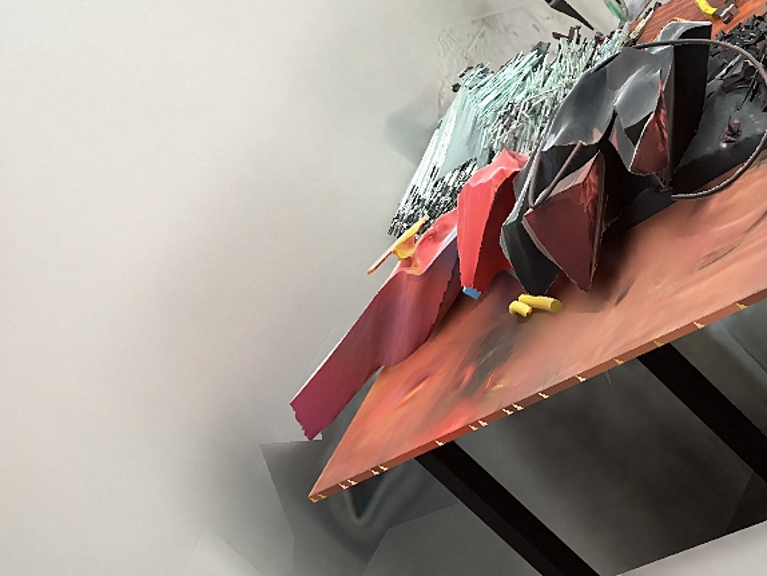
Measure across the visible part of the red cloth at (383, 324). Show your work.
Actual size ≈ 8.8 cm
Edge pixels: (365, 310), (416, 349)
Apparent size = √((416 − 365)² + (349 − 310)²) = 64 px
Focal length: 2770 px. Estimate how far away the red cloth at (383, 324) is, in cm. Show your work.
Distance = focal length × actual size / apparent size = 2770 × 8.8 / 64 = 380.9 cm
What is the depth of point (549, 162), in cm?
340.8
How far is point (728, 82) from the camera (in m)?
3.383
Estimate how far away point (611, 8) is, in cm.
449.2
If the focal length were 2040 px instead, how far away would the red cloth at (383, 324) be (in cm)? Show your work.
Distance = focal length × actual size / apparent size = 2040 × 8.8 / 64 = 280.5 cm
